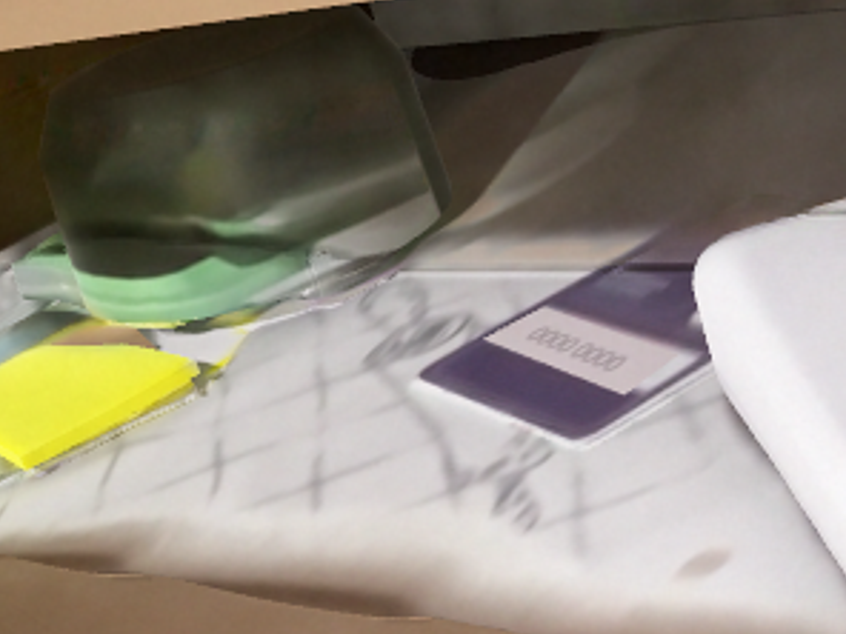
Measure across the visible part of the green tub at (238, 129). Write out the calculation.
True size ≈ 8.1 cm
Opposite edges: (51, 202), (431, 126)
Apparent size = √((431 - 51)² + (202 - 126)²) = 388 px
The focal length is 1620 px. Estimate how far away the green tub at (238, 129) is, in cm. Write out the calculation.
Depth = focal length × true size / apparent size = 1620 × 8.1 / 388 = 33.8 cm
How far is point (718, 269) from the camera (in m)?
0.228
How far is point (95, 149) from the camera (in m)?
0.324
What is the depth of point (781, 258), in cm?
22.1
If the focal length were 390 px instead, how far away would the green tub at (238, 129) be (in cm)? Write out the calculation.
Depth = focal length × true size / apparent size = 390 × 8.1 / 388 = 8.1 cm
